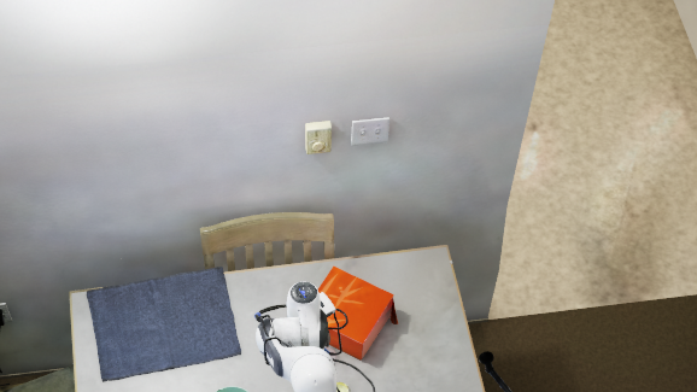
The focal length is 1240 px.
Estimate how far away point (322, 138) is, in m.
3.611
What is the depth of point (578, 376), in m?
4.618
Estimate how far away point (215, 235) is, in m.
3.862
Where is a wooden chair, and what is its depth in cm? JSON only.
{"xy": [285, 223], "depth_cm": 389.4}
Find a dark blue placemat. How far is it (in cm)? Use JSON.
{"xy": [197, 299], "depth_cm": 387.0}
